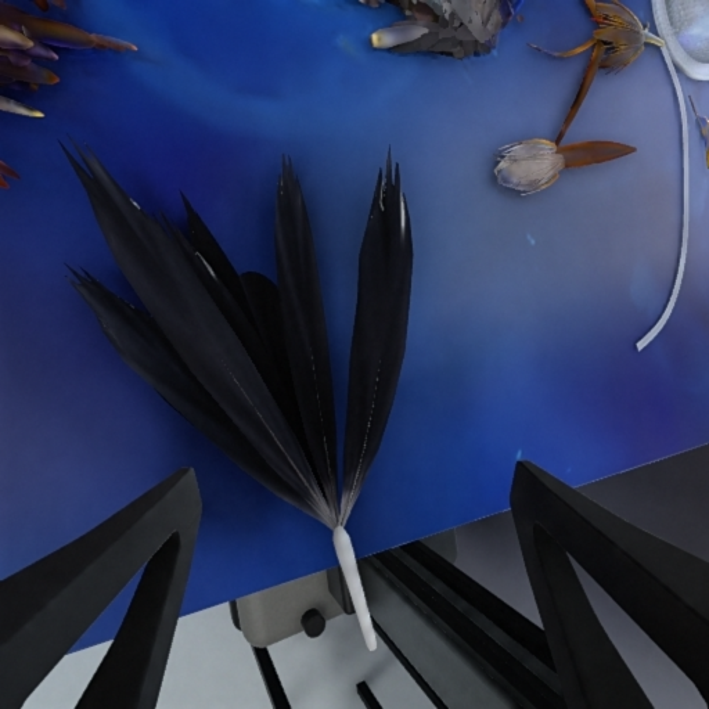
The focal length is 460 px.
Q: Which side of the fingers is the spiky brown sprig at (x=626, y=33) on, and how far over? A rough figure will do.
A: That's 6 in right.
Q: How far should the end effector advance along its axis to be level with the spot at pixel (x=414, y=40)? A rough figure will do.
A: Estimated 6 in.
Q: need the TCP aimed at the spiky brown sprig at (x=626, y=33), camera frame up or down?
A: Needs to go up.
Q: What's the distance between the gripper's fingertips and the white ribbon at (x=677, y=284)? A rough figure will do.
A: Looks like 12 in.
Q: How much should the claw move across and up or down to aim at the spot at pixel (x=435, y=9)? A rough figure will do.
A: Just 2 in right and 5 in up.
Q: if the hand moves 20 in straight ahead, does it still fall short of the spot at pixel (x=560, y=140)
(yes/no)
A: no
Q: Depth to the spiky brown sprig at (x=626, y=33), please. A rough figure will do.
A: The spiky brown sprig at (x=626, y=33) sits about 10 in away.
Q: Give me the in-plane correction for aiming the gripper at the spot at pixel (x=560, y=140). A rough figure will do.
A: Move 5 in right and 3 in up.
